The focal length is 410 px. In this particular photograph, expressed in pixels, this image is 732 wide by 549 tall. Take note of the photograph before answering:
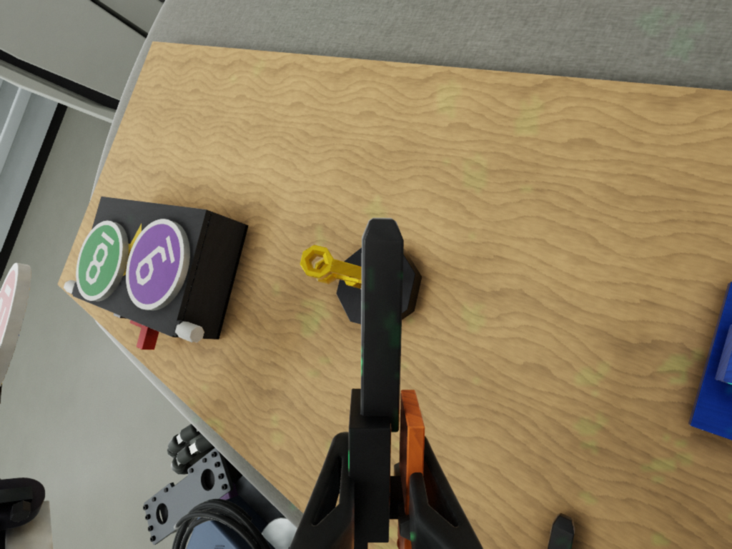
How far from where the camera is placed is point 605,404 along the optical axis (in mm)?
168

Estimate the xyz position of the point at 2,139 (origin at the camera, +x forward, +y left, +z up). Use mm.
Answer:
(1245, 1116, 414)

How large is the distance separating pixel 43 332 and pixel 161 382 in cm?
105.8

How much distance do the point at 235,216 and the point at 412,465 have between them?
25.9 cm

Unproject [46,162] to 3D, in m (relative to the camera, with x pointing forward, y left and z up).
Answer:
(1.366, 1.077, 0.377)

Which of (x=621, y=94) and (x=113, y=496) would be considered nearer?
(x=621, y=94)

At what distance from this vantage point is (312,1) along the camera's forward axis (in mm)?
325

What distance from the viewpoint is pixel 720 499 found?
0.481ft

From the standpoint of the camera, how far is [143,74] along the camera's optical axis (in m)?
0.409

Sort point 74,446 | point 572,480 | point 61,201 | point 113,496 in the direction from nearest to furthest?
point 572,480 < point 113,496 < point 74,446 < point 61,201

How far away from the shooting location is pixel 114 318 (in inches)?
14.06

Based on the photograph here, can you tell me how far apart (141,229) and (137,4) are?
0.791 meters

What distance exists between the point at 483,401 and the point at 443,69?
18.5cm

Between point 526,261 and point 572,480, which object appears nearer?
point 572,480

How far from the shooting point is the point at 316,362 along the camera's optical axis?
24.4 cm

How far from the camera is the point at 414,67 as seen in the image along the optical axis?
0.808ft

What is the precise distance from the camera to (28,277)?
17.4cm
